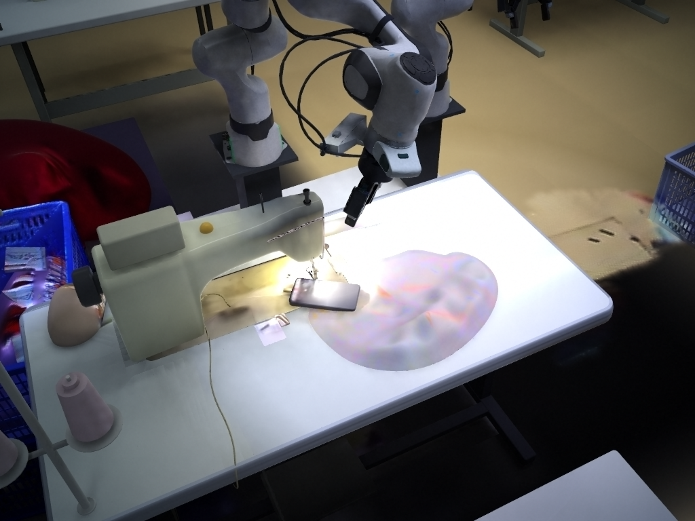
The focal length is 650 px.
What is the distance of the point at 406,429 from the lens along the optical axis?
206.2 cm

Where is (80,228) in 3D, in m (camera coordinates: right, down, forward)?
(-0.854, -0.103, 2.092)

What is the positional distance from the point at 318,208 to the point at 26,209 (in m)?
1.006

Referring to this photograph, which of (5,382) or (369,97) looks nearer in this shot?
(5,382)

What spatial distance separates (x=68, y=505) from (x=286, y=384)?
43.3 cm

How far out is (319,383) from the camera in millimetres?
1298

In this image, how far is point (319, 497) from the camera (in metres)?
1.813

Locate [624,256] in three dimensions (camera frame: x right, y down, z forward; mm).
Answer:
(1100, -15, 2603)

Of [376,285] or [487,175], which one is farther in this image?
[487,175]

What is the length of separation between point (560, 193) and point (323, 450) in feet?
5.372

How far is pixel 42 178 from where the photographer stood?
6.513ft

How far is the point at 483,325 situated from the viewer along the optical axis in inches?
54.95

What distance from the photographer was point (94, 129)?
2.602m

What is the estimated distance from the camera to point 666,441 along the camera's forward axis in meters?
2.006

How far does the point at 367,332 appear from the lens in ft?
4.506

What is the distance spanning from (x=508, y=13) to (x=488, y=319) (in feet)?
2.365

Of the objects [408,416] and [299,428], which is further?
[408,416]
